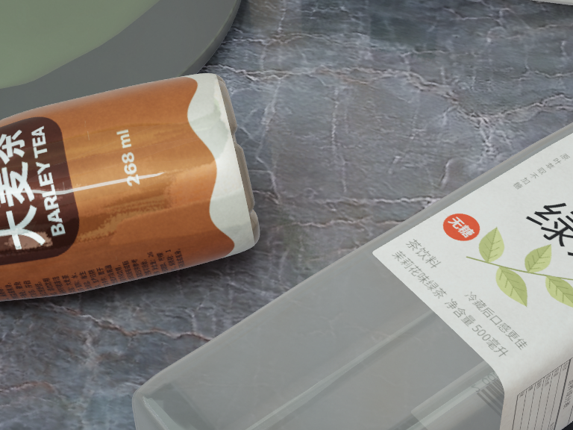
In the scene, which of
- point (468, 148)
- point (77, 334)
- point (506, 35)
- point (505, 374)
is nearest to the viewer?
point (505, 374)

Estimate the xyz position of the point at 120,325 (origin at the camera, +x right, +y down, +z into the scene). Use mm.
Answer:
(-52, 35, 442)

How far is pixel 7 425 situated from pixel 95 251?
0.191 ft

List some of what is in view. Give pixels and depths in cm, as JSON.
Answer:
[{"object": "brown plastic bottle", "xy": [116, 171], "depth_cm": 41.0}]

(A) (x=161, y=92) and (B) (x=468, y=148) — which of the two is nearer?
(A) (x=161, y=92)

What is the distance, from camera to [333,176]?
0.48 m

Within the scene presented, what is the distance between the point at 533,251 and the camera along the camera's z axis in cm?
38.9

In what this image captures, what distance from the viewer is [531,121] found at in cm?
49.8

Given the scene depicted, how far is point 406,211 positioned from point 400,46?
81 mm

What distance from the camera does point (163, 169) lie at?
411 mm

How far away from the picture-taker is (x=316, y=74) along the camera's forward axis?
1.691 feet

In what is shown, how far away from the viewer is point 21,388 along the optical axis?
427 millimetres

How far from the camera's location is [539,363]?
1.212ft

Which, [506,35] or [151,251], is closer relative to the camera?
[151,251]

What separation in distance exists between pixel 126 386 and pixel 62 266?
4.2 centimetres

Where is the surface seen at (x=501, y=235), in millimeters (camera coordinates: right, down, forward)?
(60, 6, 392)

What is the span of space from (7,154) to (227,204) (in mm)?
66

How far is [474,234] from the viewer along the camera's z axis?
0.39 metres
